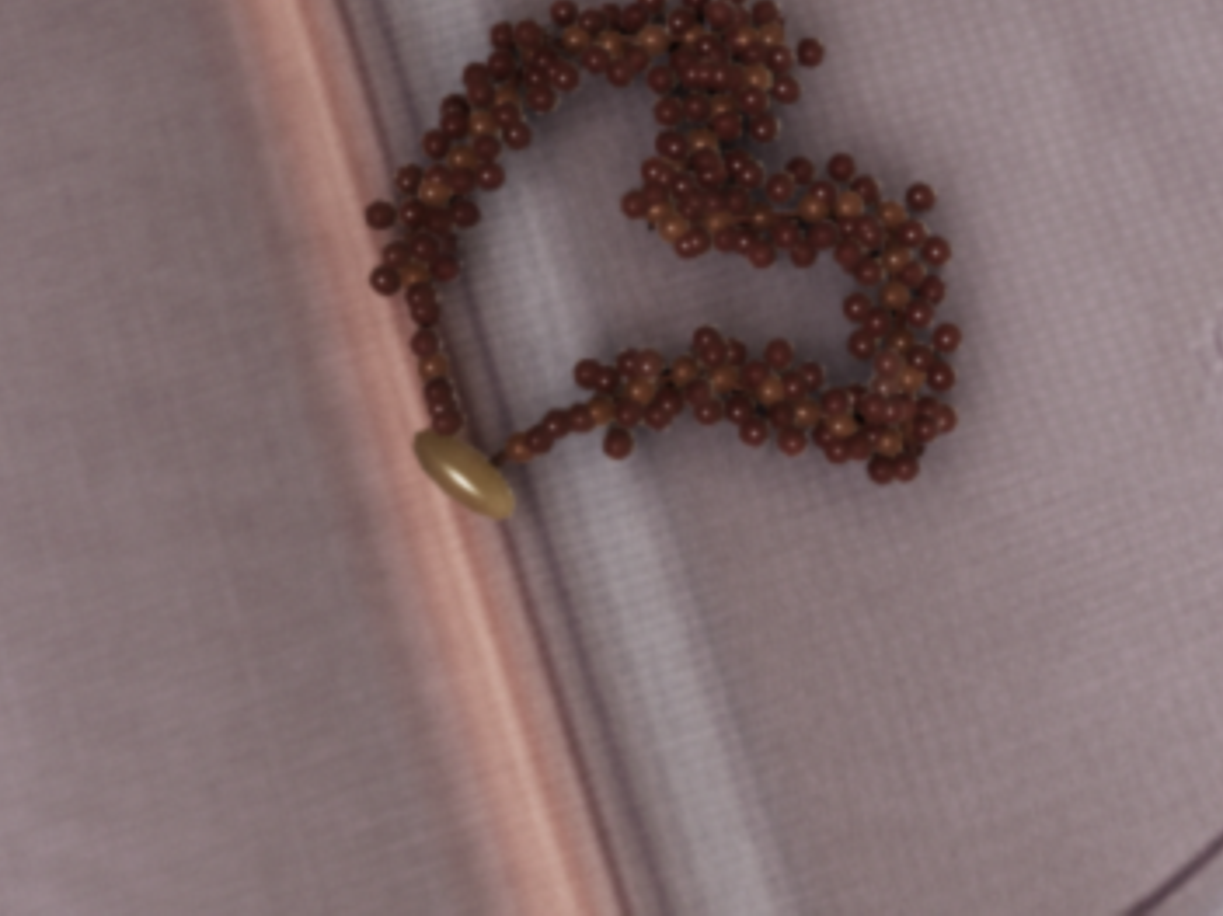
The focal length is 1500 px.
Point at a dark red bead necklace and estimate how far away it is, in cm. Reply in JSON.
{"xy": [405, 269], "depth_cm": 11.8}
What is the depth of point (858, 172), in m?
0.126
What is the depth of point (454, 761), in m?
0.112
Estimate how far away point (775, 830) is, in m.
0.114
